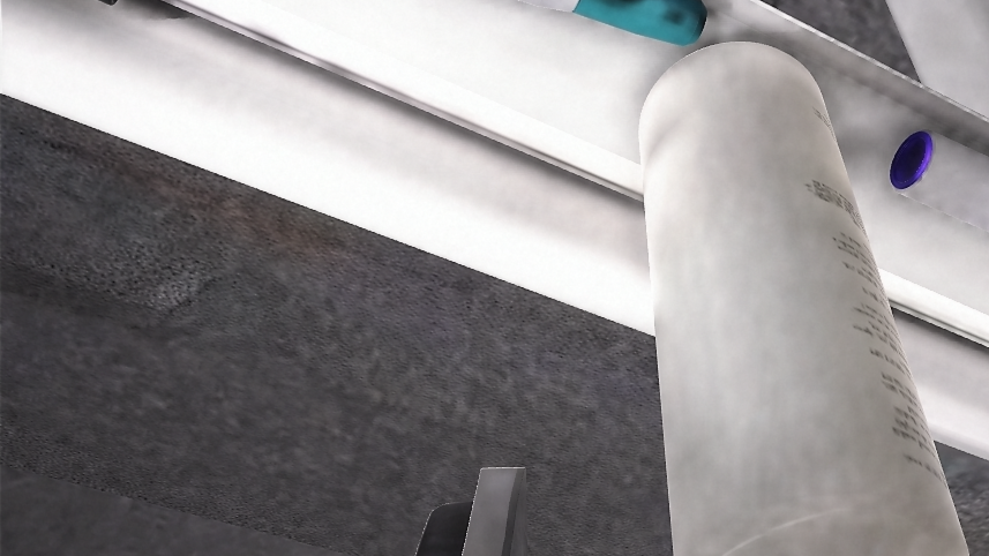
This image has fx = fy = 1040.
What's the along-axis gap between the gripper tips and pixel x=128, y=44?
Around 95 millimetres.
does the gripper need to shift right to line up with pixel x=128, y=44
No.
